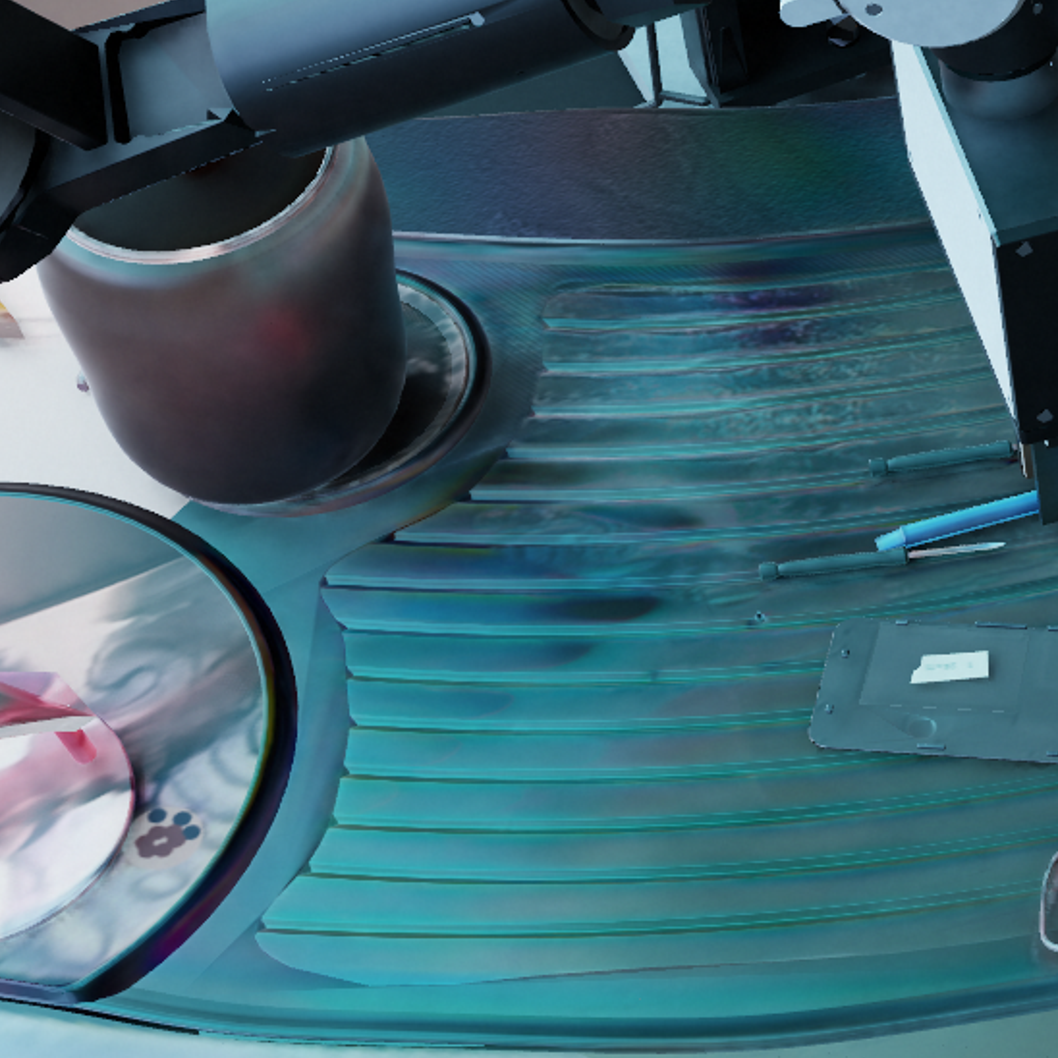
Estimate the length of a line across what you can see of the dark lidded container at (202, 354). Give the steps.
Physical size: about 10.8 cm
Edges: (88, 389), (399, 295)
Size in the image = sqrt((399 - 88)^2 + (389 - 295)^2) = 325 px
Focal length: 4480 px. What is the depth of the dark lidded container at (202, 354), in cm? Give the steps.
Distance from the camera = focal length * physical size / size in the image = 4480 * 10.8 / 325 = 148.9 cm
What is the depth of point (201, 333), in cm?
145.1
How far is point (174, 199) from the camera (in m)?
1.46
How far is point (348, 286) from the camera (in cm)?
147.0
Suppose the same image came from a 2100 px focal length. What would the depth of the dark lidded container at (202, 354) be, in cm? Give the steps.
Distance from the camera = focal length * physical size / size in the image = 2100 * 10.8 / 325 = 69.8 cm
